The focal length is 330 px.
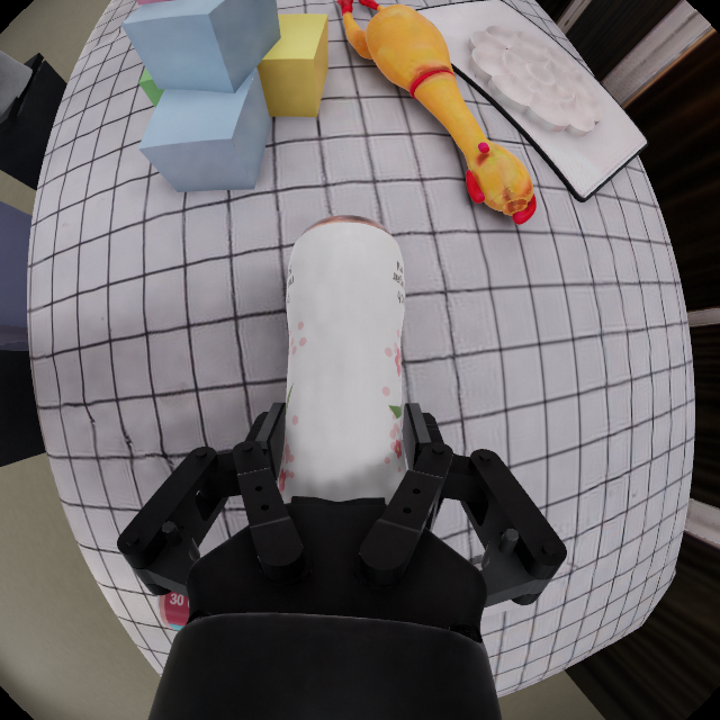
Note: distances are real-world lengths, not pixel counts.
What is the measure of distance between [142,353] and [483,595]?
0.267m

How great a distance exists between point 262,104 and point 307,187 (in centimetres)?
8.0

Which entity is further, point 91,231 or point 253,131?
point 91,231

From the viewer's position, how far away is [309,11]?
0.769 feet

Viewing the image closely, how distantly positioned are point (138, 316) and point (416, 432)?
8.94 inches

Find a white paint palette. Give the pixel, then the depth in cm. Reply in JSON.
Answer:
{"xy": [519, 54], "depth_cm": 24.3}

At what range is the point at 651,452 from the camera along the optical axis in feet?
0.856

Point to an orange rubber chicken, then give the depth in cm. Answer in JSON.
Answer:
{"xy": [494, 182], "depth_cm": 21.3}

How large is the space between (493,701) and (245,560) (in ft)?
0.232

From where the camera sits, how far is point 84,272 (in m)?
0.221

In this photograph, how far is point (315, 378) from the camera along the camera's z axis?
13.5cm

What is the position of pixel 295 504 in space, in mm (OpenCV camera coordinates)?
(-21, 47, 100)

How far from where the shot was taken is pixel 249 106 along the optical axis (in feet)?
0.568

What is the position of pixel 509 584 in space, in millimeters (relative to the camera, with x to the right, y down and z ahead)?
(42, 64, 74)

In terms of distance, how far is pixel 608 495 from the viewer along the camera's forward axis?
10.08 inches

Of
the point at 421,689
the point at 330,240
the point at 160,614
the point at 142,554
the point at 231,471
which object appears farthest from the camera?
the point at 160,614

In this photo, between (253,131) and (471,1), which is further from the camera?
(471,1)

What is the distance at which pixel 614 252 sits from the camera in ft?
0.842

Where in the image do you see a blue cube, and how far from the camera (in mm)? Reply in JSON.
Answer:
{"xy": [165, 42], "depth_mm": 110}

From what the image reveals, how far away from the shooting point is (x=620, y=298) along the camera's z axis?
25.7 cm
